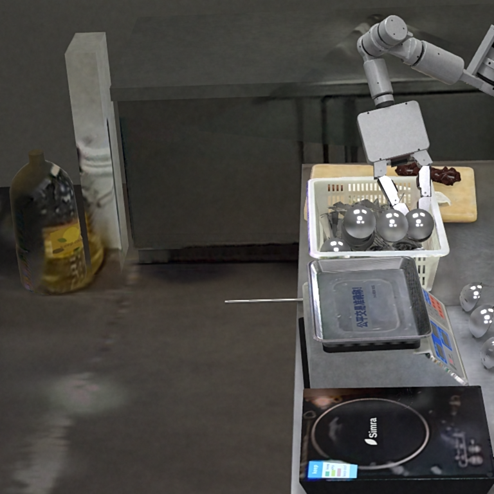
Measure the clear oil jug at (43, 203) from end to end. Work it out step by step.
Real size ~ 53.7 cm
Endpoints: (36, 149), (55, 293)
Size in pixels = sqrt((55 - 36)**2 + (293 - 149)**2) = 145 px
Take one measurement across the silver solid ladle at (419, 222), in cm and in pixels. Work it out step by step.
Real size ~ 7.2 cm
Endpoints: (418, 208), (421, 238)
Size in pixels = sqrt((421 - 418)**2 + (238 - 208)**2) = 30 px
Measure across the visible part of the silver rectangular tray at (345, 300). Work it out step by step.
Real size ~ 23.8 cm
Endpoints: (309, 302), (424, 297)
Size in pixels = sqrt((424 - 309)**2 + (302 - 297)**2) = 115 px
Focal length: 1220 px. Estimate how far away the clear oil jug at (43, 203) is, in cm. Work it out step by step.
Depth = focal length * real size / size in pixels = 1220 * 53.7 / 145 = 451.8 cm
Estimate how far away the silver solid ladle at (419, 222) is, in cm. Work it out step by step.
Depth = focal length * real size / size in pixels = 1220 * 7.2 / 30 = 292.8 cm
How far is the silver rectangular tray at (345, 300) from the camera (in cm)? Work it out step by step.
Depth = focal length * real size / size in pixels = 1220 * 23.8 / 115 = 252.5 cm
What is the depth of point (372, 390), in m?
2.379
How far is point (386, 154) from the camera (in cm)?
296.1
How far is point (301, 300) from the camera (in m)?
2.815
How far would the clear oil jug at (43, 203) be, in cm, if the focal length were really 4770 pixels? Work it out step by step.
Depth = focal length * real size / size in pixels = 4770 * 53.7 / 145 = 1766.5 cm
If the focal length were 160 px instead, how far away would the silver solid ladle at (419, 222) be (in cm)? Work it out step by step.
Depth = focal length * real size / size in pixels = 160 * 7.2 / 30 = 38.4 cm
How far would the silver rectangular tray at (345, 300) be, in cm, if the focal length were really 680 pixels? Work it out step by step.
Depth = focal length * real size / size in pixels = 680 * 23.8 / 115 = 140.7 cm
